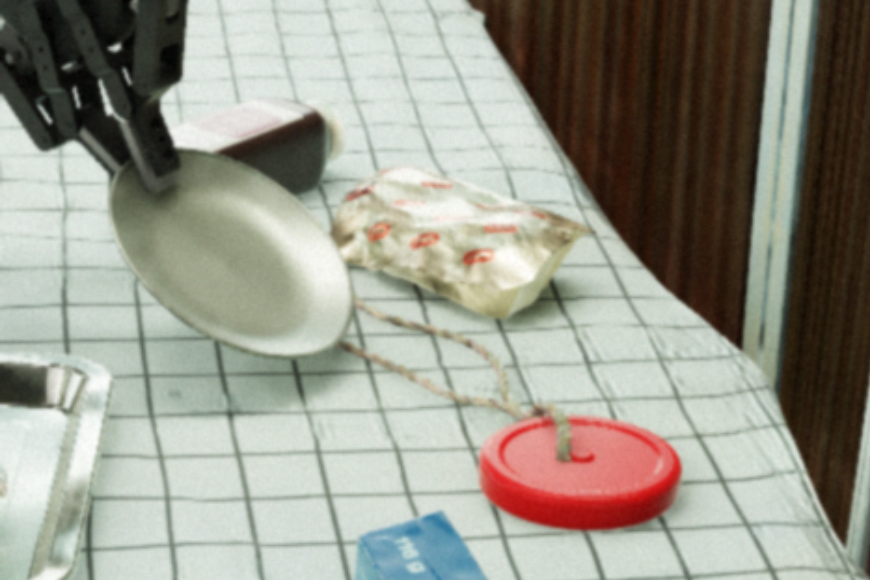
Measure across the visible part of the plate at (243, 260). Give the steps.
Actual size ~ 13.5 cm
Edges: (119, 169), (342, 337)
Apparent size = sqrt((342 - 119)**2 + (337 - 169)**2) = 279 px
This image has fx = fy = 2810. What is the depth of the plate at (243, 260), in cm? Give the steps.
Depth = focal length * actual size / apparent size = 2810 * 13.5 / 279 = 136.0 cm
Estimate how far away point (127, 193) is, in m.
1.364
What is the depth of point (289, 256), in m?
1.415
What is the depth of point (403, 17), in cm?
191.9
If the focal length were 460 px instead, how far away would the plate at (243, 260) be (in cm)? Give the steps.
Depth = focal length * actual size / apparent size = 460 * 13.5 / 279 = 22.3 cm
